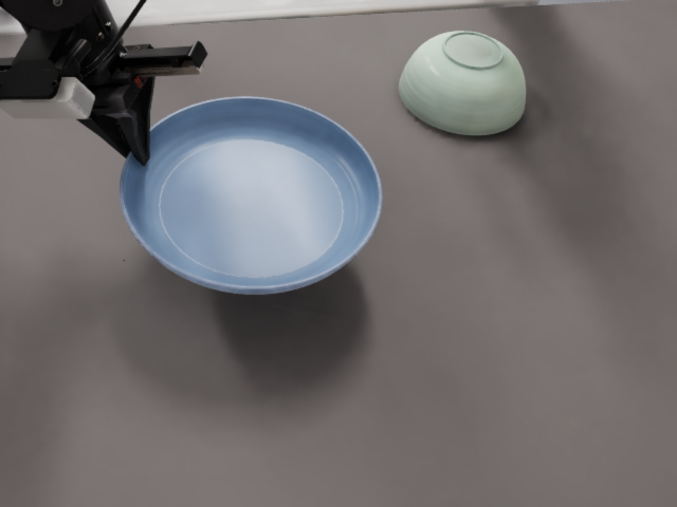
### Need depth of the green bowl seen at (479,89) from the camera.
74.8cm.

### Need depth of the blue plate seen at (213,222) from the camera.
58.3cm.

### Need depth of pixel (430,0) from the camera.
92.6cm.

### Need depth of pixel (578,486) from the camera.
53.5cm.

### Need depth of pixel (574,318) from the camera.
63.2cm.

### Need depth of pixel (236,86) from the camera.
78.9cm.

### In this image, is pixel (91,192) over 100cm away from the camera? Return a boolean.
False

